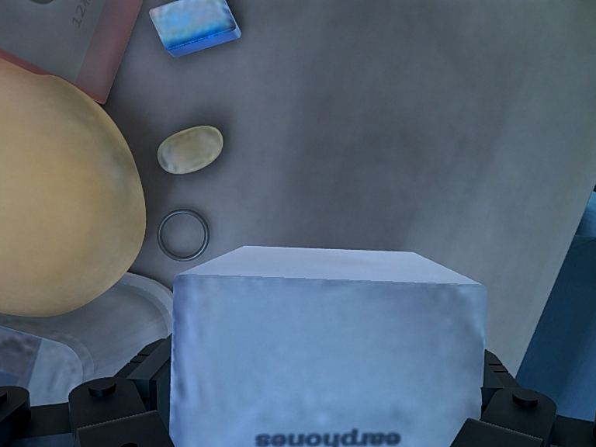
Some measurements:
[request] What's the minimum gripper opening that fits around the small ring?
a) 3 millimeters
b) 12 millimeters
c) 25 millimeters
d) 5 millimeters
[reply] c) 25 millimeters
